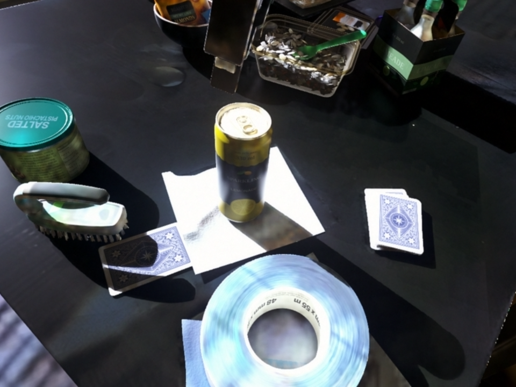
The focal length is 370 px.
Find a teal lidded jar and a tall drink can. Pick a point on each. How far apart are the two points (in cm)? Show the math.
Teal lidded jar: at (59, 166), depth ≈ 42.9 cm
Tall drink can: at (238, 127), depth ≈ 35.6 cm
Offset across the image ≈ 22.8 cm
Depth offset = 42.9 - 35.6 = 7.3 cm
Straight-line distance = √(offset across the image² + depth offset²) = √(22.8² + 7.3²) = 23.9 cm
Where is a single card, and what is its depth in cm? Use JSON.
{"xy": [129, 272], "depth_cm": 38.9}
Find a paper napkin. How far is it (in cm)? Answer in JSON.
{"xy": [199, 206], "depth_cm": 45.5}
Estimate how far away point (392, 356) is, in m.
0.383
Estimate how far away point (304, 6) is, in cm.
77.6
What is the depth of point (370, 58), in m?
0.740
